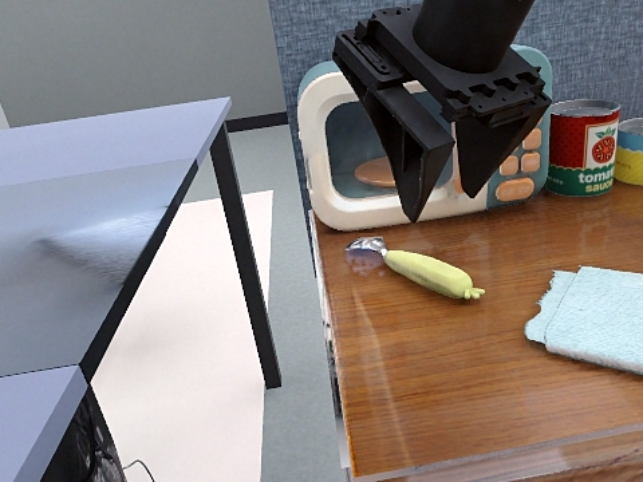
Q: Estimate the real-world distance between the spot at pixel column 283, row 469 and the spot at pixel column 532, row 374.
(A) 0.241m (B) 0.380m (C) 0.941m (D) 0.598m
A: (C)
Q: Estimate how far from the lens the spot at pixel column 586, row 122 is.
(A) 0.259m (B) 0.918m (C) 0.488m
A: (C)
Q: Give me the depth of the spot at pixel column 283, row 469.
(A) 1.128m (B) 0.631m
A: (A)
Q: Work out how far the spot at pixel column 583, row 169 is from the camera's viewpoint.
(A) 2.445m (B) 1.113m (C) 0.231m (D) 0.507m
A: (D)
